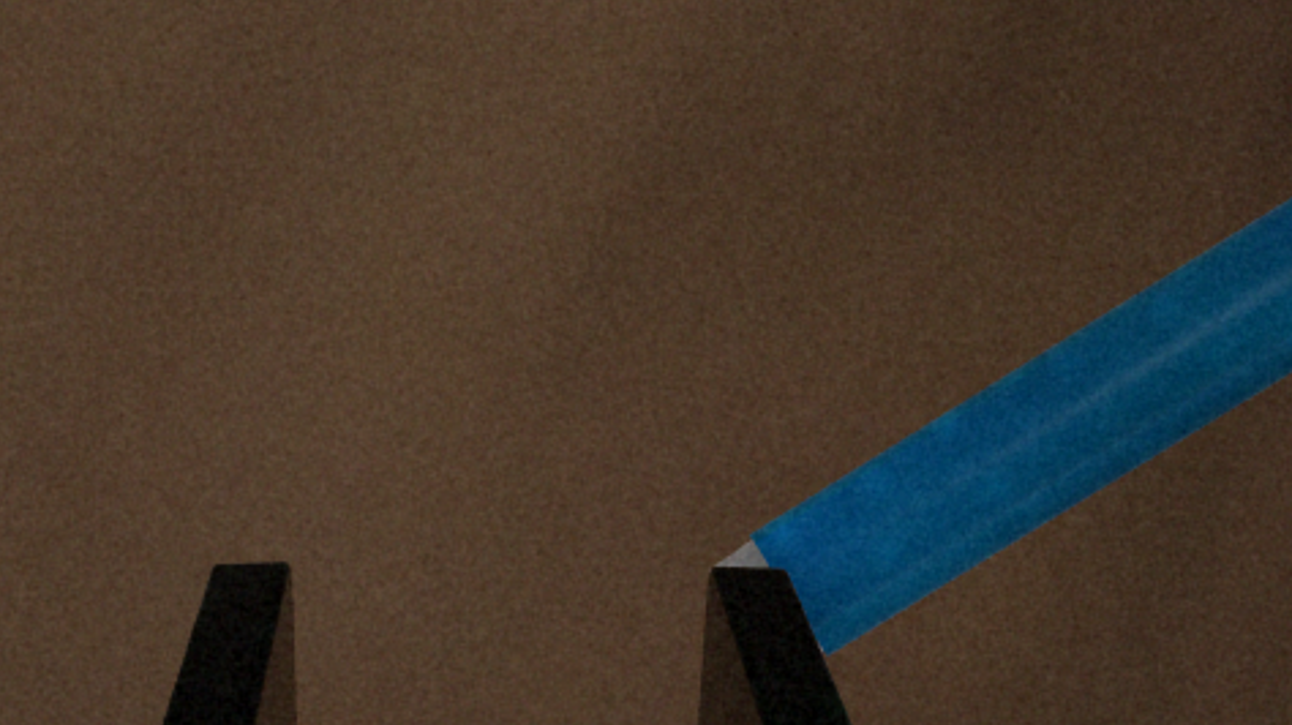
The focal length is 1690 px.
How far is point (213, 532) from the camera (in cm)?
34.9
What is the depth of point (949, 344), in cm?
34.8
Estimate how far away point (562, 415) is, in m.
0.348
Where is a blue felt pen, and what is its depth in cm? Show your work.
Pixel: (1039, 453)
Opposite edges: (1022, 365), (1099, 490)
Span in pixels = sqrt((1099 - 1022)^2 + (490 - 365)^2) = 147 px
Actual span ≈ 1.5 cm
Distance from the camera = focal length * actual span / span in pixels = 1690 * 1.5 / 147 = 17.2 cm
